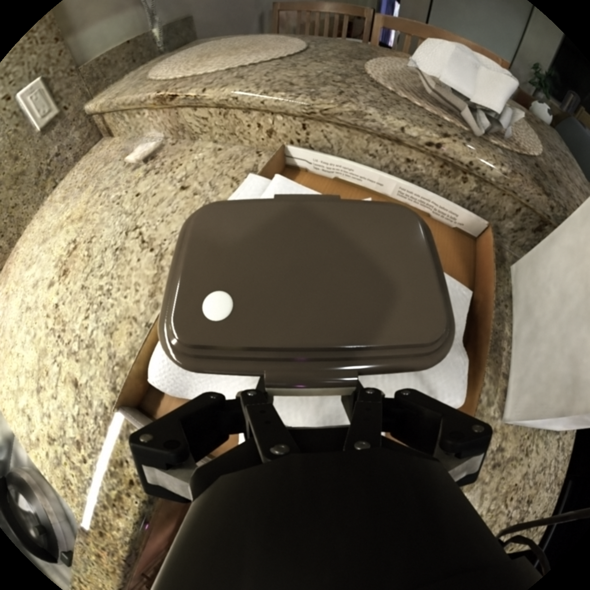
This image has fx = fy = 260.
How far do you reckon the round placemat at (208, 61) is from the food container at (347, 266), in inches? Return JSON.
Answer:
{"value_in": 22.2}
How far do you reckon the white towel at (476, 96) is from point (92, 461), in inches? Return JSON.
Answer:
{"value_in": 26.5}
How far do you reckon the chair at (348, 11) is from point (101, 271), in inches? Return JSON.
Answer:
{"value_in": 53.3}
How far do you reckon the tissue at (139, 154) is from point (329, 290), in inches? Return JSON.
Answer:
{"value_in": 19.7}
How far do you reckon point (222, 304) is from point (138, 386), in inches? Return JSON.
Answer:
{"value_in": 7.2}
